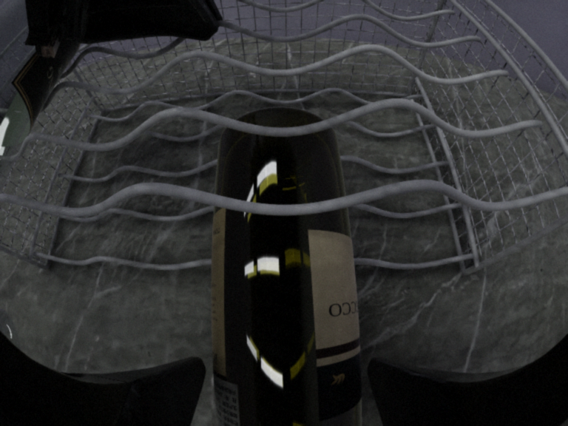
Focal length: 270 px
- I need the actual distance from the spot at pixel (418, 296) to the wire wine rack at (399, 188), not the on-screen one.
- about 0.133 metres
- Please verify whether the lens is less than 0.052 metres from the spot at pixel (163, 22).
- nope
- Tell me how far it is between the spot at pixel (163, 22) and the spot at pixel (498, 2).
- about 0.419 metres
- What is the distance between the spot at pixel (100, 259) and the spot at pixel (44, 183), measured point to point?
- about 0.170 metres
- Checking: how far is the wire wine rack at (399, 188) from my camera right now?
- about 0.083 metres
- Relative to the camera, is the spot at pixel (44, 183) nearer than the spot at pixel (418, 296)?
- nope
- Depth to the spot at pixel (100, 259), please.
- about 0.170 metres
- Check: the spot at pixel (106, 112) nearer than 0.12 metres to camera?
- nope
